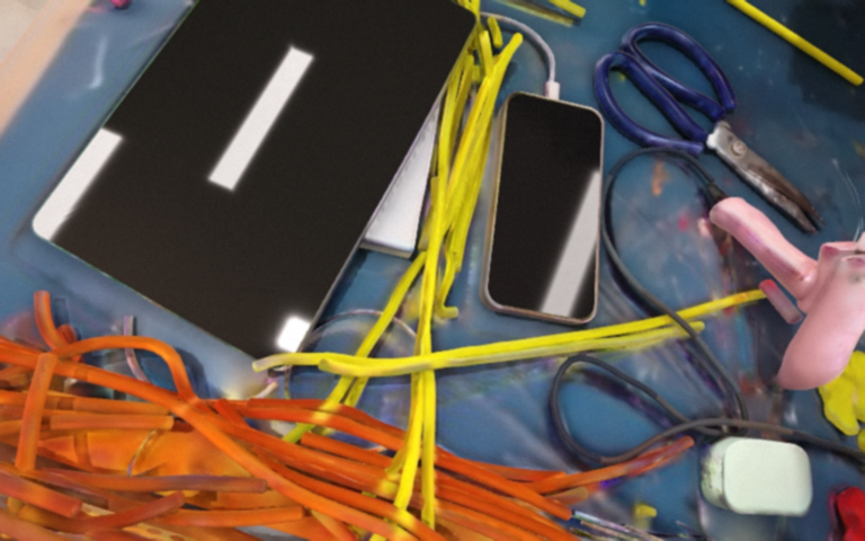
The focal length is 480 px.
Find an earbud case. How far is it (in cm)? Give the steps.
Position in the image: (747, 482)
Edge pixels: (700, 472), (811, 479)
Apparent size = sqrt((811 - 700)^2 + (479 - 472)^2) = 111 px
Physical size: about 6.5 cm
Distance = focal length * physical size / apparent size = 480 * 6.5 / 111 = 28.1 cm
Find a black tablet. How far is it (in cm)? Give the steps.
Position in the image: (257, 241)
Edge pixels: (147, 64), (386, 199)
Apparent size = sqrt((386 - 147)^2 + (199 - 64)^2) = 274 px
Physical size: about 16.1 cm
Distance = focal length * physical size / apparent size = 480 * 16.1 / 274 = 28.2 cm
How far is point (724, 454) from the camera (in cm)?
28.8
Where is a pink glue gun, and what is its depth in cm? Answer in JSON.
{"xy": [821, 285], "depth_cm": 27.1}
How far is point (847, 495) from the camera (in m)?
0.310
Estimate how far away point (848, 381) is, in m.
0.328
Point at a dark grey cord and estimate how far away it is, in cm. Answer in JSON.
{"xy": [743, 422], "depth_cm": 30.1}
